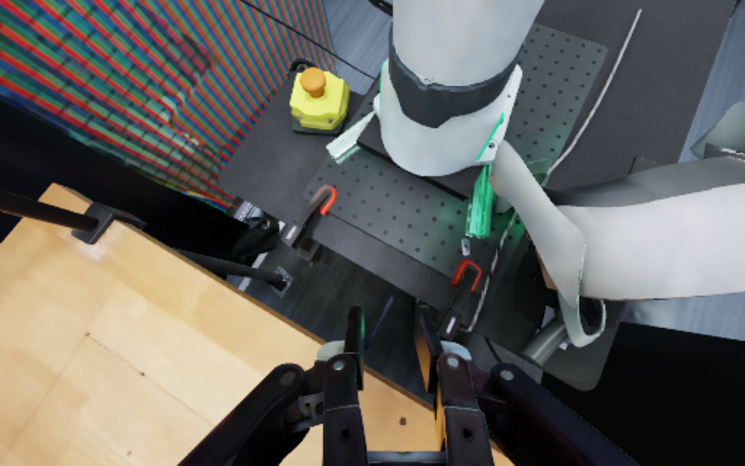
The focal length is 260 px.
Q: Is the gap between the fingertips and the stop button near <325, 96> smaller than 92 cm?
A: yep
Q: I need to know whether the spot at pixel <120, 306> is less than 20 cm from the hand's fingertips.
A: nope
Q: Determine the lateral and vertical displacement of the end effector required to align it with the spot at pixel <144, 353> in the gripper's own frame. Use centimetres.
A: It needs 31.1 cm to the left and 16.6 cm down.
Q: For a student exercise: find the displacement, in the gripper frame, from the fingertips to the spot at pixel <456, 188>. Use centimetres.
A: Move 9.9 cm to the right, 4.2 cm up and 21.6 cm forward.
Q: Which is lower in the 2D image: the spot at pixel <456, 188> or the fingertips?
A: In the 2D image, the fingertips appear lower than the spot at pixel <456, 188>.
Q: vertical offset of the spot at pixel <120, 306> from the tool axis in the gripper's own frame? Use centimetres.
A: For the arm to point straight at the spot at pixel <120, 306>, its up/down shift in the gripper's own frame is 11.7 cm down.
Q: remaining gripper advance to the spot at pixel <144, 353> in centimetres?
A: That'd be 15.5 cm.
